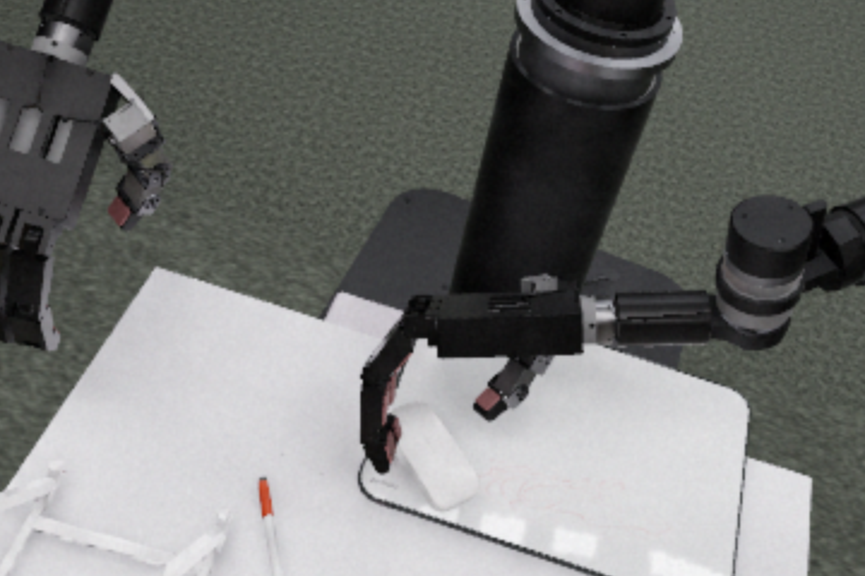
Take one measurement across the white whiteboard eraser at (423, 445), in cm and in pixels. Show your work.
Real span ≈ 12.4 cm
Opposite edges: (398, 408), (462, 503)
Span in pixels = √((462 - 398)² + (503 - 408)²) = 115 px
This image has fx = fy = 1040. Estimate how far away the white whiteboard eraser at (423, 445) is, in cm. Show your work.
Depth = focal length · real span / span in pixels = 1040 · 12.4 / 115 = 112.1 cm
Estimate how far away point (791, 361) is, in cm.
224.4
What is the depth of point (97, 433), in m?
1.056
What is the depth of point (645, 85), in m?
1.088
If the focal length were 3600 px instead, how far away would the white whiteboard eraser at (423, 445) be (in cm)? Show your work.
Depth = focal length · real span / span in pixels = 3600 · 12.4 / 115 = 388.2 cm
